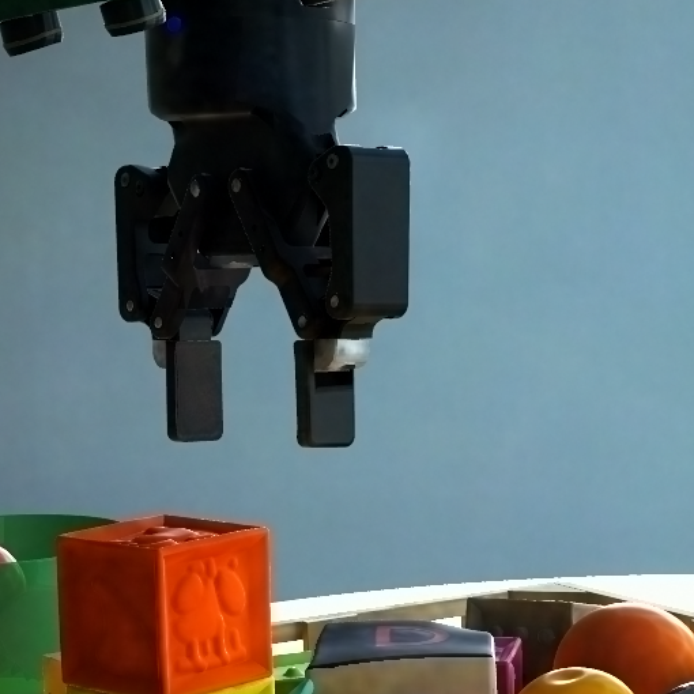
measured depth of the point at (300,45) (mm):
947
the orange red cube at (128,587) depth estimate (mm):
926
camera range to the point at (444,603) (mm):
1367
measured distance the orange red cube at (128,587) to the point at (309,199) (mm):
152
distance camera to the point at (251,125) (mm):
961
